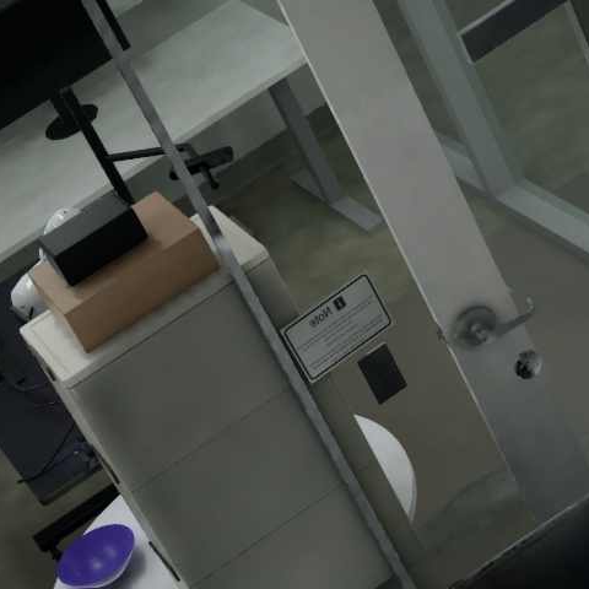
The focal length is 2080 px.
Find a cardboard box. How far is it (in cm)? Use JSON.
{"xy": [182, 258], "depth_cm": 397.6}
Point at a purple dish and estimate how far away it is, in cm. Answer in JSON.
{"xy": [98, 552], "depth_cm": 489.0}
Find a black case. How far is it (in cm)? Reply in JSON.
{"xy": [104, 238], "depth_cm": 397.7}
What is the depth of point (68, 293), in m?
3.976
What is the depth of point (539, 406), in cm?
468.0
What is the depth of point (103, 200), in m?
4.062
